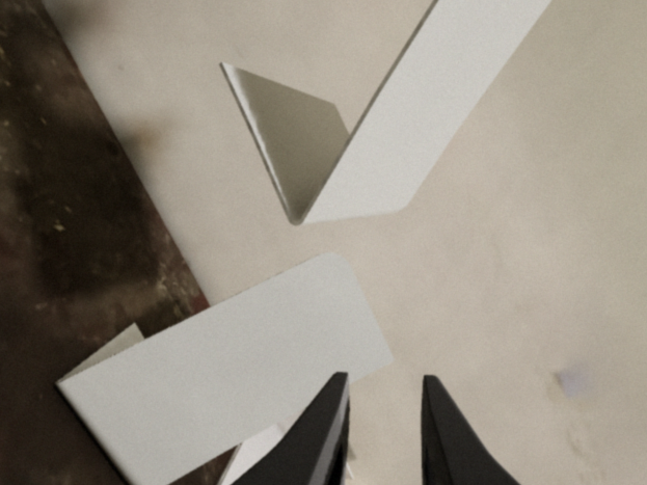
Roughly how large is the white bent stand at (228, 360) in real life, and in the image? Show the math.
True span ≈ 20.4 cm
Endpoints: (92, 435), (361, 288)
Span in the image = √((361 − 92)² + (435 − 288)²) = 307 px
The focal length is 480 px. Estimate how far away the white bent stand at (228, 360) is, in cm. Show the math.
Distance = focal length × true span / span in the image = 480 × 20.4 / 307 = 31.9 cm
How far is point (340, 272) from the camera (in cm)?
34.4
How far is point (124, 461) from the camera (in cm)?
32.5
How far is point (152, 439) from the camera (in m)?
0.329
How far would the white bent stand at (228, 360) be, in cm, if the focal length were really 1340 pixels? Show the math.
Distance = focal length × true span / span in the image = 1340 × 20.4 / 307 = 89.0 cm
